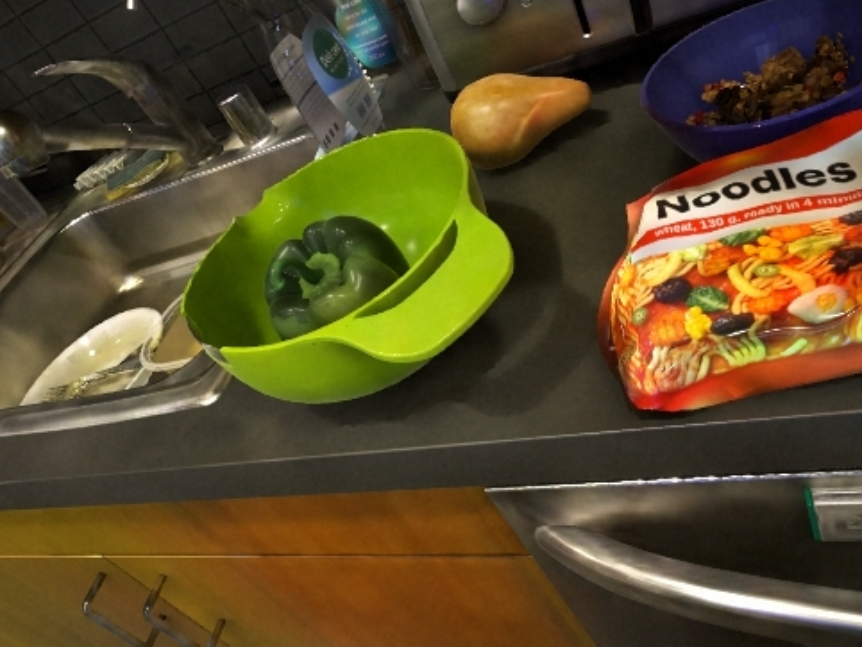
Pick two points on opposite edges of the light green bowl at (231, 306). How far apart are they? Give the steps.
True size ~ 16.2 cm
Edge pixels: (212, 357), (482, 195)
Apparent size = sqrt((482 - 212)**2 + (357 - 195)**2) = 315 px
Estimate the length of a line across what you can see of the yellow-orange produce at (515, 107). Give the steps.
True size ~ 6.0 cm
Edge pixels: (491, 75), (541, 140)
Apparent size = sqrt((541 - 491)**2 + (140 - 75)**2) = 82 px
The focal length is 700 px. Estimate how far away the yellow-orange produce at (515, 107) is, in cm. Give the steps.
Distance from the camera = focal length * true size / apparent size = 700 * 6.0 / 82 = 51.2 cm
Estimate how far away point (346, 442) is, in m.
0.40
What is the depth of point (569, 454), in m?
0.34
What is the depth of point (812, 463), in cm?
30.0
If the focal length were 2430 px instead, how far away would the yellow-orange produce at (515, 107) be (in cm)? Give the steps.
Distance from the camera = focal length * true size / apparent size = 2430 * 6.0 / 82 = 177.8 cm
